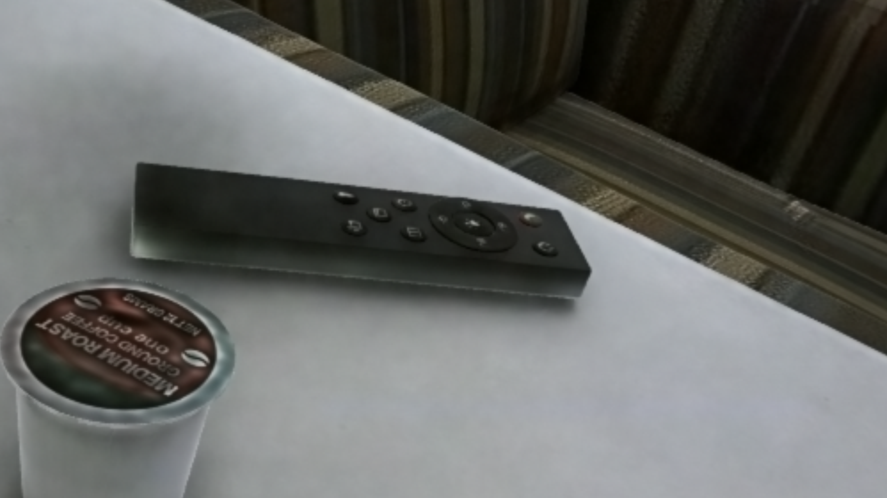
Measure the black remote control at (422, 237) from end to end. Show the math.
Actual size ≈ 15.0 cm
Opposite edges: (131, 209), (584, 254)
Size in pixels = √((584 − 131)² + (254 − 209)²) = 455 px
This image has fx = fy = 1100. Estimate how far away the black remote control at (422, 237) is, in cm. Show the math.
Distance from the camera = focal length × actual size / size in pixels = 1100 × 15.0 / 455 = 36.3 cm
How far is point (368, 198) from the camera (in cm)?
37.1
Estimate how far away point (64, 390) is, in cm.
22.3
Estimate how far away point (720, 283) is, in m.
0.40
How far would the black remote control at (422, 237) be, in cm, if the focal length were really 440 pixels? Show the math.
Distance from the camera = focal length × actual size / size in pixels = 440 × 15.0 / 455 = 14.5 cm
